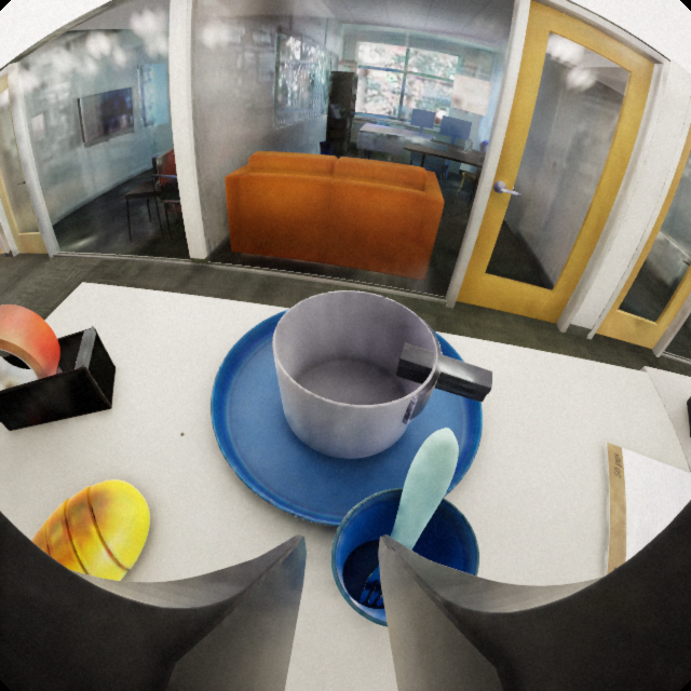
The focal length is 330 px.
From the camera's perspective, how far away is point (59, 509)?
16.0 centimetres

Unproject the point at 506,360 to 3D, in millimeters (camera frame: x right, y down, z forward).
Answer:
(191, 17, 361)

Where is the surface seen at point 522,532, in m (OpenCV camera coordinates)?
(0.145, 0.154, 0.215)

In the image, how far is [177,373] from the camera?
307 millimetres

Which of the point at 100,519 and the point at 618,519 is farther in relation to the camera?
the point at 618,519

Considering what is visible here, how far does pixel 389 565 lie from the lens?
78 mm

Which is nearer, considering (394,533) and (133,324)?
(394,533)

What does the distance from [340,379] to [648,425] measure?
406 millimetres

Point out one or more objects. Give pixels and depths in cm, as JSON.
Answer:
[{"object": "grey round pot", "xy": [353, 369], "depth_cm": 32.3}, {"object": "orange-red tape roll", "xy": [66, 373], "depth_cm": 21.6}, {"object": "utensil", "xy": [438, 458], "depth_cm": 14.3}]

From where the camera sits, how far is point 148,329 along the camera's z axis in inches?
13.66

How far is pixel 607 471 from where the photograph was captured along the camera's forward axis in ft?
0.814

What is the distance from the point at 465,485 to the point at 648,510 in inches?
8.78

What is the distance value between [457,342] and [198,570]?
13.61 inches

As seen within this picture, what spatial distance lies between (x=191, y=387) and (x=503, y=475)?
301 mm

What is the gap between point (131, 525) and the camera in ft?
0.575

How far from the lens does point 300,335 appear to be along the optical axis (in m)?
0.285

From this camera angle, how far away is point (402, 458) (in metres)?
0.260

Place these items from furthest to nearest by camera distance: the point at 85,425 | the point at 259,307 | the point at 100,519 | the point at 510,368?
the point at 259,307
the point at 510,368
the point at 85,425
the point at 100,519
